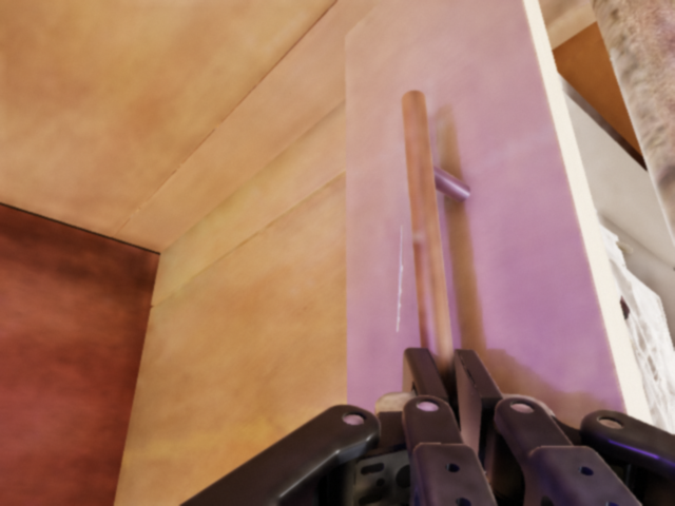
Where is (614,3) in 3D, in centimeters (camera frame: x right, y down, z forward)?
(15.2, -13.7, 27.7)

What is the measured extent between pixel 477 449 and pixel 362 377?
100mm

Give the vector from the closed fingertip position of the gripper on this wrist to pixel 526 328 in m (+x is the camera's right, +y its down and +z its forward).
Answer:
(0.032, -0.015, 0.007)

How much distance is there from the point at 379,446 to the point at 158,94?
50.4cm

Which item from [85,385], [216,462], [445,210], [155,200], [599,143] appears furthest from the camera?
[85,385]

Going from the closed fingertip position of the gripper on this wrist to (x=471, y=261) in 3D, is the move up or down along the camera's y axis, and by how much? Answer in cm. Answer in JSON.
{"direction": "up", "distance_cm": 3.7}

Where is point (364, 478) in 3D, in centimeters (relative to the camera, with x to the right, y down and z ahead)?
(0.6, 4.9, 11.0)

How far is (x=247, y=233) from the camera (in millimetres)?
613

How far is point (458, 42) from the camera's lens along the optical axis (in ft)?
0.817

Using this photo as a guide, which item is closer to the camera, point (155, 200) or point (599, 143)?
point (599, 143)

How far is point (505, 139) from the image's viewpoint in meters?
0.207

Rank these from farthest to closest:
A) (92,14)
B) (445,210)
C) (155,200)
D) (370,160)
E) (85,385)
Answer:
(85,385) → (155,200) → (92,14) → (370,160) → (445,210)

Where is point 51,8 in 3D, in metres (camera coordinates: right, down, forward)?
(-0.248, -0.212, 0.439)

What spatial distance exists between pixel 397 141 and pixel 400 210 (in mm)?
42

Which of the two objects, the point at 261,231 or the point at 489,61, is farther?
the point at 261,231

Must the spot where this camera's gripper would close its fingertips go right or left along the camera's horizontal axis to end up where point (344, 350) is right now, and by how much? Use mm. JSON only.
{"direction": "left", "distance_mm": 27}

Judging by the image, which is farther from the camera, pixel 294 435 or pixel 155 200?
pixel 155 200

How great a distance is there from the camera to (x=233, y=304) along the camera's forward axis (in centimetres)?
58.4

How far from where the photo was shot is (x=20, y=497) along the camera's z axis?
27.36 inches

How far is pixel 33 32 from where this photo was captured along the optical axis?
460 millimetres

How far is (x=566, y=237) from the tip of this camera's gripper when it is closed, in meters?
0.065

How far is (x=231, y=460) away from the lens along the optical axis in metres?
0.486

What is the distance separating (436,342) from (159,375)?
1.994 feet

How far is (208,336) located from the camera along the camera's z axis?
0.609 meters

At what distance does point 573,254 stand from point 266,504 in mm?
130

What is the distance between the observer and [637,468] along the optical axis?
11.6cm

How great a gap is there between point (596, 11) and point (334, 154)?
10.69 inches
